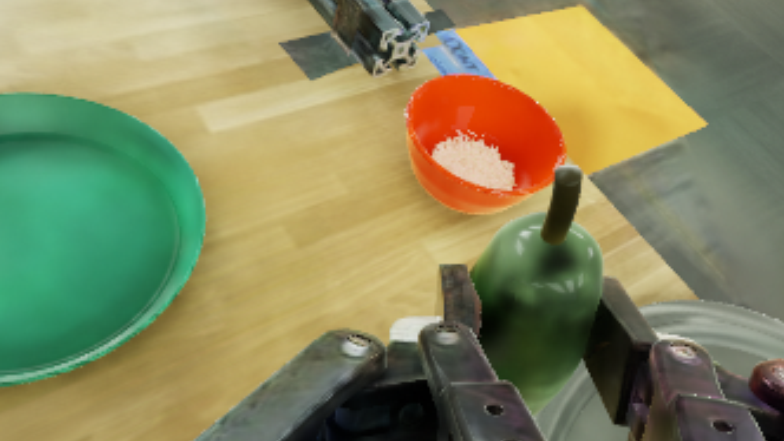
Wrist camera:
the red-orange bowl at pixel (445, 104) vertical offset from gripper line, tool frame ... up: 0.003 meters
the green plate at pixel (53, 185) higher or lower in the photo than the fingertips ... higher
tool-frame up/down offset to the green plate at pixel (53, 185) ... down: 0.026 meters
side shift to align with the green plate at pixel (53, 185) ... left: 0.240 meters
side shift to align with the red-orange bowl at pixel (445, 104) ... left: 0.011 meters
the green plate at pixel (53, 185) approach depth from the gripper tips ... 0.192 meters
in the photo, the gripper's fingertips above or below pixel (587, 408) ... above
